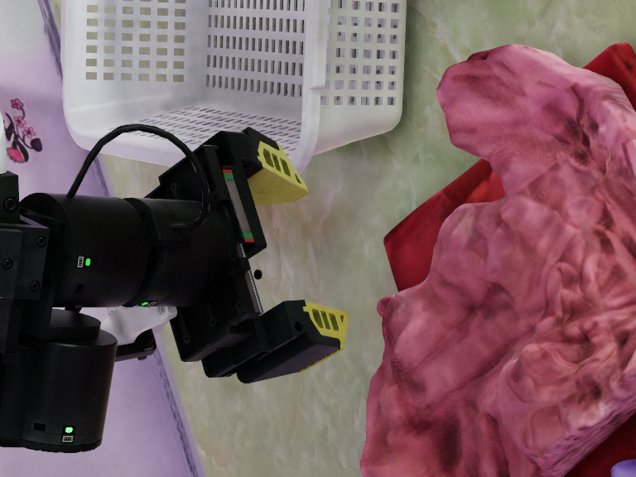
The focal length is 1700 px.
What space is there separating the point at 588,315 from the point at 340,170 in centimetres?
33.8

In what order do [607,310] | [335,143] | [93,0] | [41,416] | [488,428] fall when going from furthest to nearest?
[93,0] > [335,143] > [488,428] > [607,310] > [41,416]

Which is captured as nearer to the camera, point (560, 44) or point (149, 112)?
point (560, 44)

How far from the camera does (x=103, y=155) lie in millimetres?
1518

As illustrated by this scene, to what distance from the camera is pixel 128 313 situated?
37.09 inches

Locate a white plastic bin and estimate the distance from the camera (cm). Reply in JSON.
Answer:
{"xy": [99, 105], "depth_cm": 133.9}

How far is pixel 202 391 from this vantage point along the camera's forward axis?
1391mm

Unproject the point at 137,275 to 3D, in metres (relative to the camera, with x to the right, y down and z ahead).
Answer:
(-0.090, 0.018, 0.854)

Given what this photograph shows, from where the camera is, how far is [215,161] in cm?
91.0

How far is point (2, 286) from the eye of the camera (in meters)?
0.79

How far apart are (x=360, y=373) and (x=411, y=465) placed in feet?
0.54

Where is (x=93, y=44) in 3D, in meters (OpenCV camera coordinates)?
(-0.175, -0.152, 1.334)

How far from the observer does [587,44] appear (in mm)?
1004

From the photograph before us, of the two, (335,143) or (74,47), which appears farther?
(74,47)

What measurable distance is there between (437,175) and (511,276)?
15.7 cm

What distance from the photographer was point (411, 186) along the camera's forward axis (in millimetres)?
1150

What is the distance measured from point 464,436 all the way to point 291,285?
0.898 ft

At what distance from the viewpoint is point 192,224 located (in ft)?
2.85
